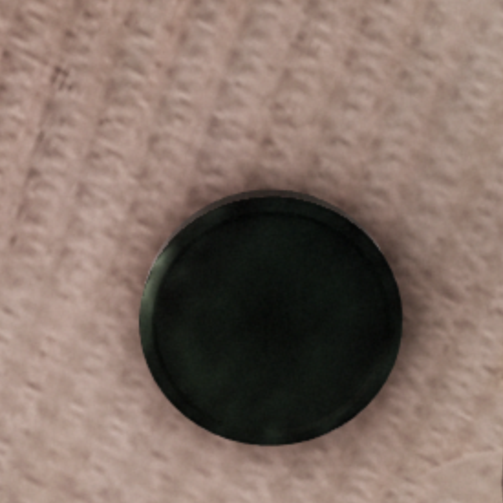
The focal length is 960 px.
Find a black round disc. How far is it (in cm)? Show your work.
Pixel: (266, 352)
Opposite edges: (139, 318), (402, 318)
Size in the image = 402 - 139 = 263 px
Actual size ≈ 5.8 cm
Depth = focal length * actual size / size in the image = 960 * 5.8 / 263 = 21.2 cm
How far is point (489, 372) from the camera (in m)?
0.224
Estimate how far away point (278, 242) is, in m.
0.208
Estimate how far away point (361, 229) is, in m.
0.207
